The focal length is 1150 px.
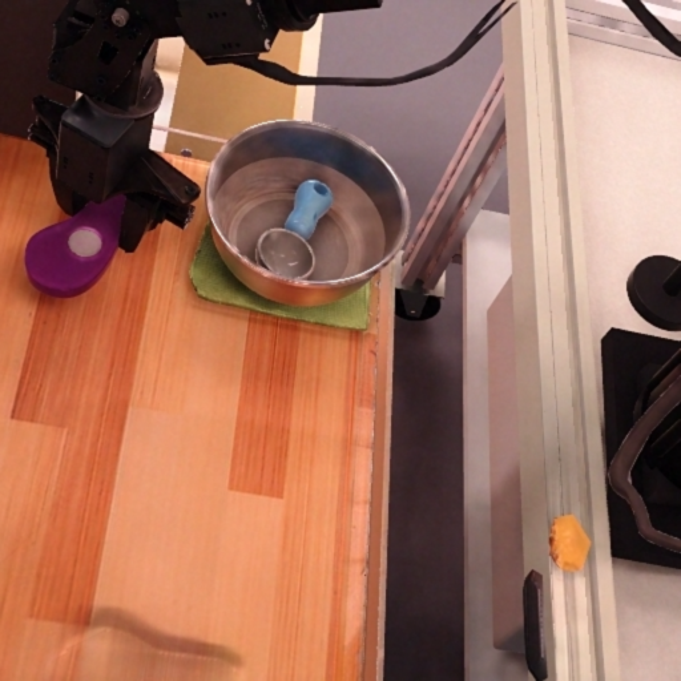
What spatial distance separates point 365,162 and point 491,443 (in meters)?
0.433

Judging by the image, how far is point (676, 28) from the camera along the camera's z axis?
0.947 meters

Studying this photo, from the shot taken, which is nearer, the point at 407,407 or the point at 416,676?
the point at 416,676

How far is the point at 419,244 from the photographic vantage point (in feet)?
4.011

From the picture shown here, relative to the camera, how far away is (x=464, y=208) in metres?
1.173

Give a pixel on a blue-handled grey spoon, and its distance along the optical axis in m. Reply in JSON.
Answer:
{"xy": [291, 258], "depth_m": 0.693}

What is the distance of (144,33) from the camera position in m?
0.504

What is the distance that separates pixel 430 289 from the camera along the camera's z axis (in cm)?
128.3

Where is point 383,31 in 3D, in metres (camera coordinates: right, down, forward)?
(0.060, -0.430, 1.599)

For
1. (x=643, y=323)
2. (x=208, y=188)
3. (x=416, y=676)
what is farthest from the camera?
(x=416, y=676)

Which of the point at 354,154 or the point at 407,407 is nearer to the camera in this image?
the point at 354,154

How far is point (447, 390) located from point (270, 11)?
88.6 cm

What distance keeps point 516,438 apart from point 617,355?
287 mm

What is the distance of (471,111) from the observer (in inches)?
61.52

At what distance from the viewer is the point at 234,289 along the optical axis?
26.79 inches

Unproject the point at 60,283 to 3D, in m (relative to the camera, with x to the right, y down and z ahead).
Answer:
(-0.150, -0.030, 0.617)

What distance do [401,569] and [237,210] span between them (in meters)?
0.595

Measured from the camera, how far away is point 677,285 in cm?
81.1
